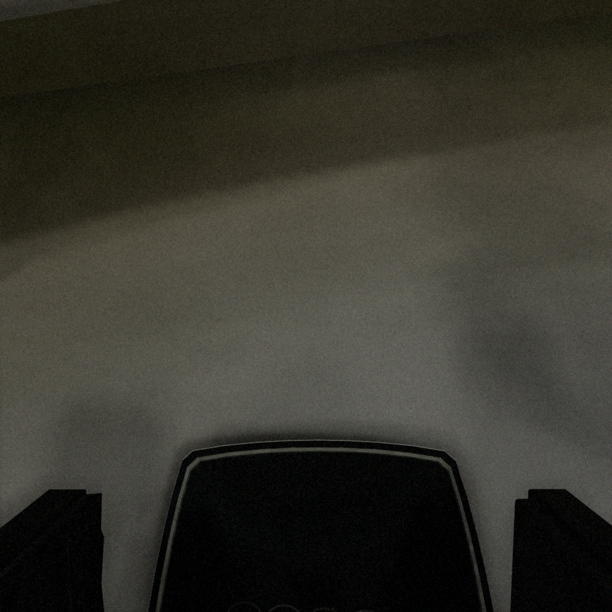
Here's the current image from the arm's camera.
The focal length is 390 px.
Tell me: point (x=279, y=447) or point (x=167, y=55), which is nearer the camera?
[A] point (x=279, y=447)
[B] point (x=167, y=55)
[A]

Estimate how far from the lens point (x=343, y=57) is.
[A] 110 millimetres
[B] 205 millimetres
[B]

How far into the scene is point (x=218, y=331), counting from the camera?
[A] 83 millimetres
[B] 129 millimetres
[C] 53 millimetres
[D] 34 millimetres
[B]

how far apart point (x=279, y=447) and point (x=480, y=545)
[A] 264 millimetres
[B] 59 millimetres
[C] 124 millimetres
[B]

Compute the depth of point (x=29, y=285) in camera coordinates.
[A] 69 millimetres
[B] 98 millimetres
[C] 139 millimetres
[C]

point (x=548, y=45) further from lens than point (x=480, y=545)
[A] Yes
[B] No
[A]

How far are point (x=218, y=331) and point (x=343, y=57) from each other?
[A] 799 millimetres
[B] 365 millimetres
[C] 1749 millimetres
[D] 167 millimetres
[D]

